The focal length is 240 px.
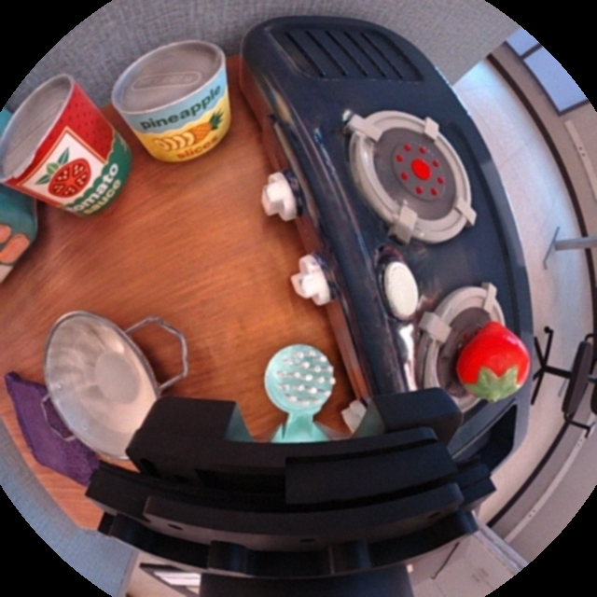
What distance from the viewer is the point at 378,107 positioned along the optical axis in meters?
0.104

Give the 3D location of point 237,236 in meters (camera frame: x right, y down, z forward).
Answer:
(-0.037, -0.037, 0.139)

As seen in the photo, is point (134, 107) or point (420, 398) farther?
point (134, 107)

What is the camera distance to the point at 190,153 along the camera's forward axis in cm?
12.5

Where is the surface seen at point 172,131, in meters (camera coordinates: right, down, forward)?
(-0.068, -0.090, 0.097)

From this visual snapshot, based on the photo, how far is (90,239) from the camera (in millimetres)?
122

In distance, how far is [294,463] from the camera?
0.033m

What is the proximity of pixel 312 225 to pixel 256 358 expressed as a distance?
85mm

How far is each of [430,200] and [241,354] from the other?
14.0 cm

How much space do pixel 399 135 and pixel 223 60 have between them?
0.345ft

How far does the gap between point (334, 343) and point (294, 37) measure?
215 millimetres

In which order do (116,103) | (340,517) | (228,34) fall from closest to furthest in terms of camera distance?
(340,517)
(116,103)
(228,34)

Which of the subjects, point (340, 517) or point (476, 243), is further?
point (476, 243)

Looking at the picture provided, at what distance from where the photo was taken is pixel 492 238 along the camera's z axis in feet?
0.408

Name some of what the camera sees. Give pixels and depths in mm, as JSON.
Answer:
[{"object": "mint green brush", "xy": [308, 387], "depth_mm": 126}, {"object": "silver metal pan", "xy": [91, 348], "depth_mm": 122}, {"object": "tomato sauce can", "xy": [95, 163], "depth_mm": 87}, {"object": "red toy fruit", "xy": [491, 358], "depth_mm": 85}]

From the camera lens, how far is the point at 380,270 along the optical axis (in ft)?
0.353

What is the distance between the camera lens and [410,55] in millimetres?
107

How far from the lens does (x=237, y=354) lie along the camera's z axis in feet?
0.466
